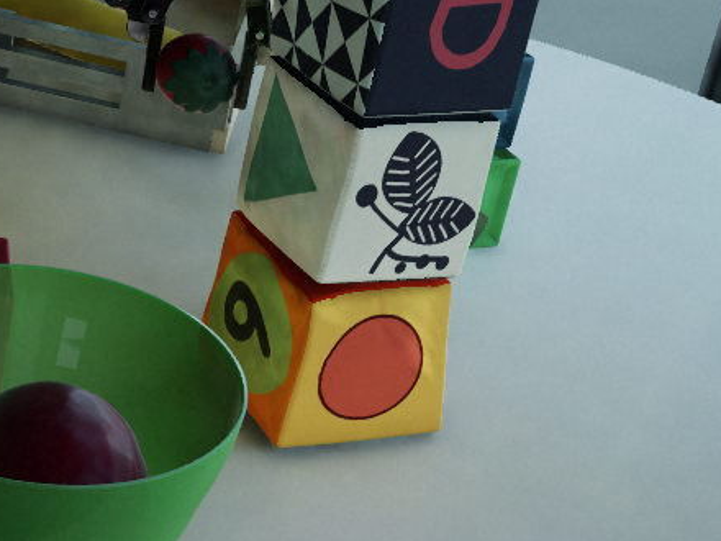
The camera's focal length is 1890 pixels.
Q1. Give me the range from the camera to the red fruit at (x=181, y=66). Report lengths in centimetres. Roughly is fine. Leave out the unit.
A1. 99

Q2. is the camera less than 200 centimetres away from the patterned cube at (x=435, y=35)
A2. Yes

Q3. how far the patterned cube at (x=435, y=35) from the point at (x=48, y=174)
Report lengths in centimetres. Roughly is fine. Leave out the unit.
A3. 34

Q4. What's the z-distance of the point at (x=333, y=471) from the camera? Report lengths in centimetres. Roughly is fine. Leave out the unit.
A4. 83

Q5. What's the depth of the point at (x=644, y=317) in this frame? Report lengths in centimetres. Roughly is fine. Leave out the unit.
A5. 103

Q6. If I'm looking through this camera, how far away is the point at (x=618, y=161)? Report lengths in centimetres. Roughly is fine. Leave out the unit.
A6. 123

